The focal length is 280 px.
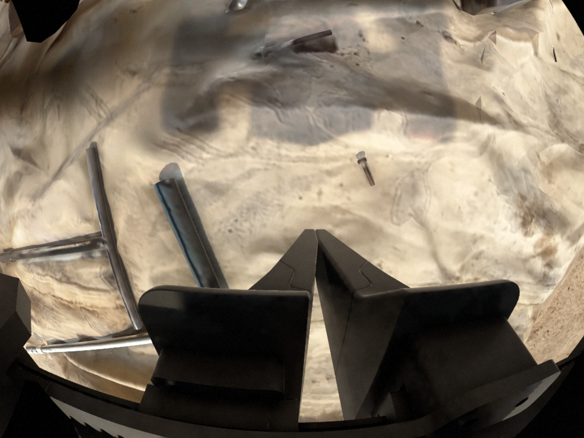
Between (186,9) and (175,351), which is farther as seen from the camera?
(186,9)

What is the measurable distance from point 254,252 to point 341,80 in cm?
12.2

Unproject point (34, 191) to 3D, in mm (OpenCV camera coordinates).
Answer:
(-226, -24, 168)

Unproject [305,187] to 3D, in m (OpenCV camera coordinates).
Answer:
(0.008, -0.020, 0.171)

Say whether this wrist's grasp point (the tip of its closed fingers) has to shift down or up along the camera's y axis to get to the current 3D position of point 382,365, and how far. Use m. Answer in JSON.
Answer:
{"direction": "down", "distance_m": 0.020}

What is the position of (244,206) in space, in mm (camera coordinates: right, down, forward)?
(-30, -8, 172)

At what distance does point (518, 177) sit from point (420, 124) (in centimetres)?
9.7

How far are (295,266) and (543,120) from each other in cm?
25.2

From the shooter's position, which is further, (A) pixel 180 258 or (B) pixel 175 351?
(A) pixel 180 258

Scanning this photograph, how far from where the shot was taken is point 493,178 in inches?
6.16

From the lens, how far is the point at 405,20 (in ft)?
0.493

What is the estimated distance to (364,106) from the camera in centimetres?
15.0

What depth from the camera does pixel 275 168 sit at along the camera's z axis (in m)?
0.166

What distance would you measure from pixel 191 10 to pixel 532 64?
10.66 inches

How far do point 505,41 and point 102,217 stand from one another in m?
0.332

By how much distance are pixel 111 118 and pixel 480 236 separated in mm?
285

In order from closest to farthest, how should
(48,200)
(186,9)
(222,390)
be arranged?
(222,390)
(186,9)
(48,200)

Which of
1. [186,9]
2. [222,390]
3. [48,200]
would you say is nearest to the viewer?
[222,390]

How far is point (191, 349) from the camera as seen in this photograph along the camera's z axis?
4.5 centimetres

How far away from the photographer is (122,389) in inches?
7.37

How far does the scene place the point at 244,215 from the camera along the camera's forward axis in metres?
0.174

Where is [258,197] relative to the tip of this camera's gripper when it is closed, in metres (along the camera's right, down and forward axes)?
(-0.030, -0.023, 0.056)

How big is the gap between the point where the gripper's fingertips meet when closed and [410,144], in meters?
0.100

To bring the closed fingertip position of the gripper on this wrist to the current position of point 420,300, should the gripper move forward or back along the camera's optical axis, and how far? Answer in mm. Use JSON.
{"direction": "back", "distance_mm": 75}

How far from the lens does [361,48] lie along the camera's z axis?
0.522ft

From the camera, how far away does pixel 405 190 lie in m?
0.168
